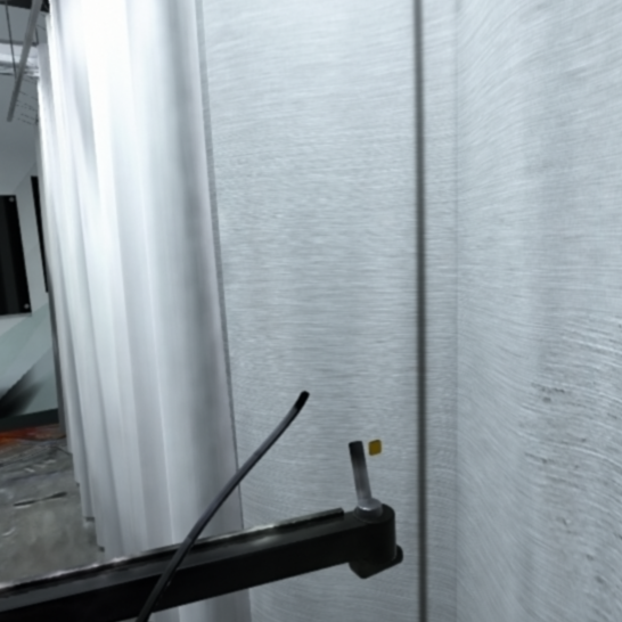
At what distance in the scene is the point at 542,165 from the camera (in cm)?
38.9

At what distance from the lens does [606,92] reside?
0.34 metres

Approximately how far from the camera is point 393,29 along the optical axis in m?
0.57

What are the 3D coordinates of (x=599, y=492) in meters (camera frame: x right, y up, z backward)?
(0.206, -0.129, -0.362)

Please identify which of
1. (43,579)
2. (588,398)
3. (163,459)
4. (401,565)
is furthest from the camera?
(163,459)

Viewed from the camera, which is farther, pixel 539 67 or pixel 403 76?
pixel 403 76

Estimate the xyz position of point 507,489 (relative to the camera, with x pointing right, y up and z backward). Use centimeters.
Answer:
(17.5, -15.9, -45.4)

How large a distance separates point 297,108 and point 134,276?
1.03 metres

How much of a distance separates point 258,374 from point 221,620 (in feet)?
1.68

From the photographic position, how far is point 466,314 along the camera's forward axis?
552 millimetres

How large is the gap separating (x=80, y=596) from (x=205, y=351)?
2.040 feet

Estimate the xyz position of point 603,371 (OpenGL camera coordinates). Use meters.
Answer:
(0.202, -0.042, -0.355)

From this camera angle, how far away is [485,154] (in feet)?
1.56

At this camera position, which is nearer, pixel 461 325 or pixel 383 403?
pixel 461 325

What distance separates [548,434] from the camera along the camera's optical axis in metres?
0.40

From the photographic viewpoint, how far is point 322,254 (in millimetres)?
619

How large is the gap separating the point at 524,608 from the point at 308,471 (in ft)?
0.97

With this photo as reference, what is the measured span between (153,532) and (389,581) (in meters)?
1.19

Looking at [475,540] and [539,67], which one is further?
[475,540]

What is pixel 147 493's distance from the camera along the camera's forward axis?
159.6 centimetres

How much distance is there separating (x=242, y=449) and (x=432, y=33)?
1.820 ft

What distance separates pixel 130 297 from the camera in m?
1.52

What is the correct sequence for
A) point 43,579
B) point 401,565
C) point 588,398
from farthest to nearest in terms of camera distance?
point 401,565 → point 588,398 → point 43,579
